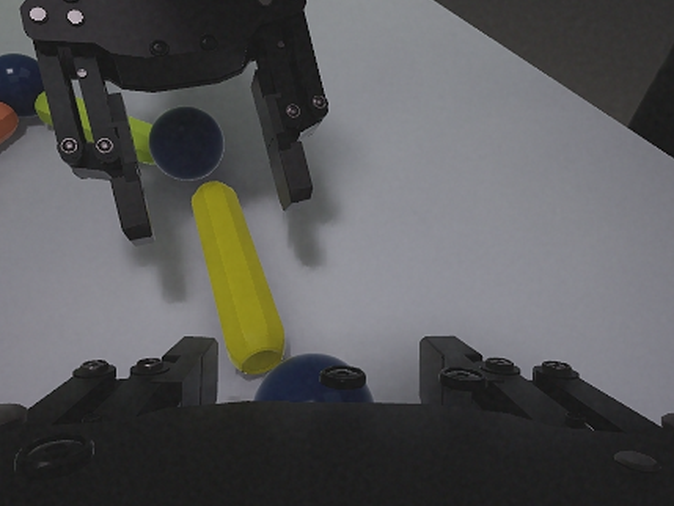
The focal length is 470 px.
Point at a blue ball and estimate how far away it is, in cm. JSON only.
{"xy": [186, 150], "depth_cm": 20.1}
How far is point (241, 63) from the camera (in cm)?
17.3
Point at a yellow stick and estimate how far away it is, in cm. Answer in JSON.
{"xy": [266, 348], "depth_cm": 14.2}
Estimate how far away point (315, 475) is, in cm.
4.5
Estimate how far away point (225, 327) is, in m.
0.15
